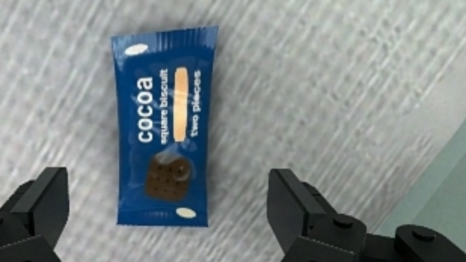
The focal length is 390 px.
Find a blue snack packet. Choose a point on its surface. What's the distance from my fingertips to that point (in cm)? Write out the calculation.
Where the fingertips would meet: pixel (169, 188), depth ≈ 15.1 cm
Blue snack packet: pixel (168, 140), depth ≈ 21.1 cm
Ahead = object depth − fingertip depth = 21.1 − 15.1 = 6.0 cm
Right of the fingertips ≈ -0.2 cm
Down from the fingertips ≈ -1.4 cm
Total distance = √(ahead² + right² + down²) = √(6.0² + (-0.2)² + (-1.4)²) = 6.2 cm
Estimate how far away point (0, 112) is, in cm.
22.0
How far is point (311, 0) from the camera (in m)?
0.213
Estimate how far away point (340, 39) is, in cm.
21.8
